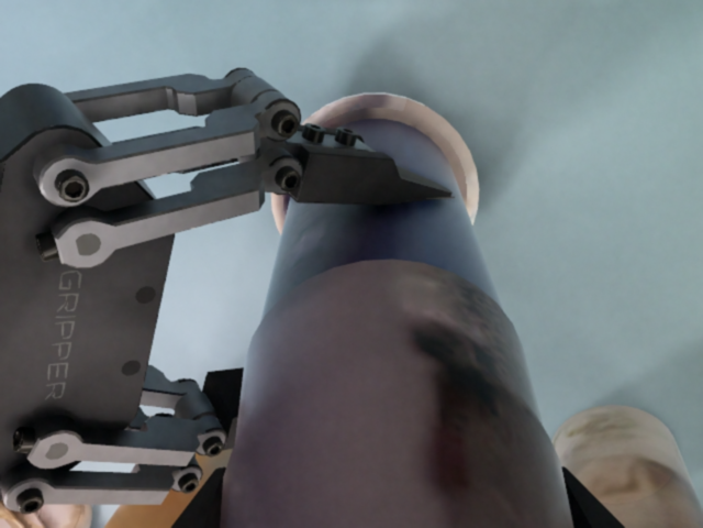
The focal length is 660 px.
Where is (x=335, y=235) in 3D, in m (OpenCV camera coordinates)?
(-0.004, -0.007, 0.166)

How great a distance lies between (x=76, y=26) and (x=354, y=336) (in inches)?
10.28

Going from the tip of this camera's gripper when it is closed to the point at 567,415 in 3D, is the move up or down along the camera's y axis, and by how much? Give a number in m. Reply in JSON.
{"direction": "down", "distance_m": 0.038}

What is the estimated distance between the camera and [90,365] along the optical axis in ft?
0.480

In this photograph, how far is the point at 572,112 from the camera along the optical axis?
11.12 inches

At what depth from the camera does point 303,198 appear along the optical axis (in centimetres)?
15.6

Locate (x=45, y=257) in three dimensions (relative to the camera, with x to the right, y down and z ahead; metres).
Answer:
(-0.056, -0.001, 0.121)

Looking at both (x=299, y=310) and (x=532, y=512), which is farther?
(x=299, y=310)

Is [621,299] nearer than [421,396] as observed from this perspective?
No

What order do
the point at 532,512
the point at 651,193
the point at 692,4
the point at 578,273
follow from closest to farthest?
the point at 532,512
the point at 692,4
the point at 651,193
the point at 578,273

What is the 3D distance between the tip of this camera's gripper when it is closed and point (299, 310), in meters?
0.036

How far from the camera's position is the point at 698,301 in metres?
0.304

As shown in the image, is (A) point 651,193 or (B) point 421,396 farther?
(A) point 651,193

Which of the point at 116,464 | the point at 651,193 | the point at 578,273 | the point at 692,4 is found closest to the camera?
the point at 692,4

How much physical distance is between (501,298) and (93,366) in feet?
0.717

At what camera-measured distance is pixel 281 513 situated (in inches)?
3.67

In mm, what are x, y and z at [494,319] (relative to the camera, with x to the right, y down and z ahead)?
(31, 12, 140)

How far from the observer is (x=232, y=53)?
0.301 meters

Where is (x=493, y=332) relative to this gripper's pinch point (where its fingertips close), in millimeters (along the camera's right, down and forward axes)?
(21, -26, 0)

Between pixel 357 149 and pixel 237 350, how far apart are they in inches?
8.78

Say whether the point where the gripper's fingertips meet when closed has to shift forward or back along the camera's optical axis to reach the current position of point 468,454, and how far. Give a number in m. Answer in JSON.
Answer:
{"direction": "back", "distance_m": 0.038}

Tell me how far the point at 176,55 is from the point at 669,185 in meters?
0.229

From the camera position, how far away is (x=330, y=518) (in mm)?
88

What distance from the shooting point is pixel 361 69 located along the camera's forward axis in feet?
0.960

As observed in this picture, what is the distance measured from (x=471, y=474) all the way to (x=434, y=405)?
0.043 ft

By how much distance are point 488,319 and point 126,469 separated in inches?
13.71

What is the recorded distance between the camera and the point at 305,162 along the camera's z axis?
0.152 metres
